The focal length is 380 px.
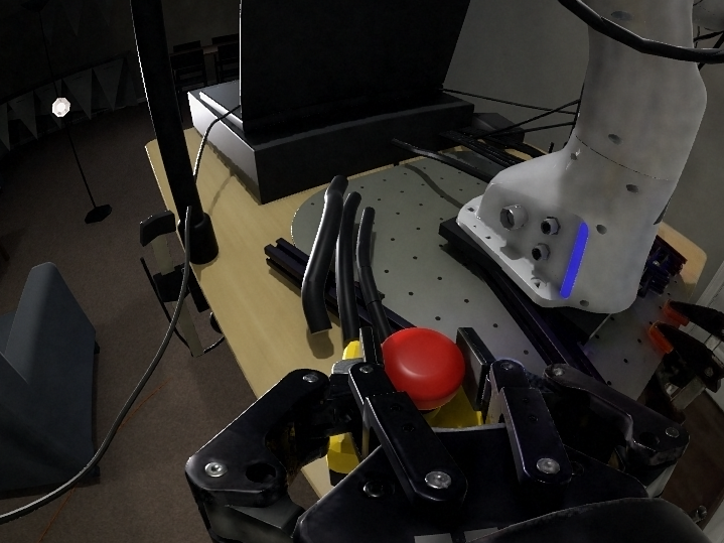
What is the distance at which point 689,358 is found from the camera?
29.2 centimetres

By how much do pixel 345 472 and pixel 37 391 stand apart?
1.296 metres

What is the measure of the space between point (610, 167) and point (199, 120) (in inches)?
28.50

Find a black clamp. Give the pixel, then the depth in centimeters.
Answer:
(722, 330), 30.6 centimeters

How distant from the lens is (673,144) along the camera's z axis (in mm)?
213

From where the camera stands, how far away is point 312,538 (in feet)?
0.196

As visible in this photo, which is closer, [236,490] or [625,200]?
[236,490]

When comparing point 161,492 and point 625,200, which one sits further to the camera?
point 161,492

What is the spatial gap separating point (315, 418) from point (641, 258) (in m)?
0.330

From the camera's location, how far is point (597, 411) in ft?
0.335

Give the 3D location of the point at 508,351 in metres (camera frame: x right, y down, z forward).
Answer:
(0.134, 0.073, 0.327)

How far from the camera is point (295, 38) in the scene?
0.435 m

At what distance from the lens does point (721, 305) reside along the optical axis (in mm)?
1223

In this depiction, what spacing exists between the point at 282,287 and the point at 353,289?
0.315ft

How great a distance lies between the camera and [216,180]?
56.8 centimetres

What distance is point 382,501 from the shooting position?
0.231ft

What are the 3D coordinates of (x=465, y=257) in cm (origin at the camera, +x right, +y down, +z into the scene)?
(11.9, -1.6, 42.6)

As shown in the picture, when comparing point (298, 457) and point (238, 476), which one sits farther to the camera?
point (298, 457)
